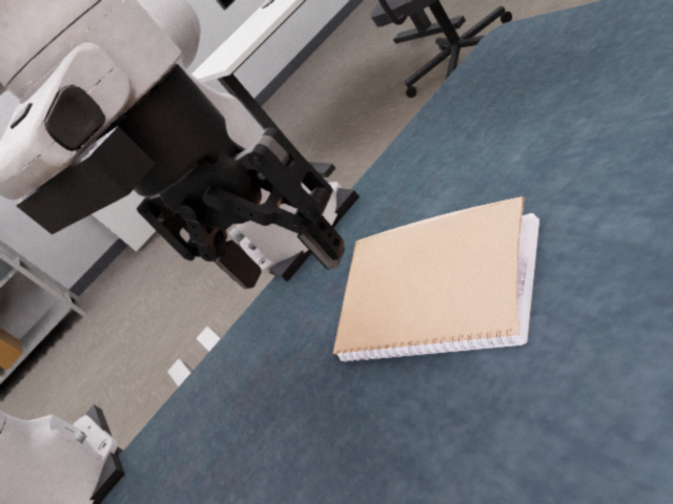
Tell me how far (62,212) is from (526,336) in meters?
0.367

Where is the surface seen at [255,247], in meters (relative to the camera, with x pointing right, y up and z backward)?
(-0.125, 0.007, -0.822)

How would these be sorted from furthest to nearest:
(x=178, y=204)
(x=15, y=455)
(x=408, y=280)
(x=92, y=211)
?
1. (x=15, y=455)
2. (x=408, y=280)
3. (x=178, y=204)
4. (x=92, y=211)

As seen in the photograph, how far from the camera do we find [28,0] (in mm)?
259

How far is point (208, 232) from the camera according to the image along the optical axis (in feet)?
1.277

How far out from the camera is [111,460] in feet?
2.326

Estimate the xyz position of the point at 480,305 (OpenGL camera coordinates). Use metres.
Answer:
(0.132, -0.049, -0.491)

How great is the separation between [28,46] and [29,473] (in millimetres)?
574

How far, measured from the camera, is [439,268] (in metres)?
0.546

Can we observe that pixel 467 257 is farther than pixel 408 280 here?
No

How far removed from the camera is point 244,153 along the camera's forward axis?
1.069 ft

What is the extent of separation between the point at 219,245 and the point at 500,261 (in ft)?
0.853

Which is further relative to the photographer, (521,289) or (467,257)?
(467,257)

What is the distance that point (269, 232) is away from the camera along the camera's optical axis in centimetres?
77.0

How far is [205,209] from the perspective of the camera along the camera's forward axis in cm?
36.5

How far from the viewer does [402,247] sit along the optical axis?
59.7 cm

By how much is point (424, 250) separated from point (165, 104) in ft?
1.116
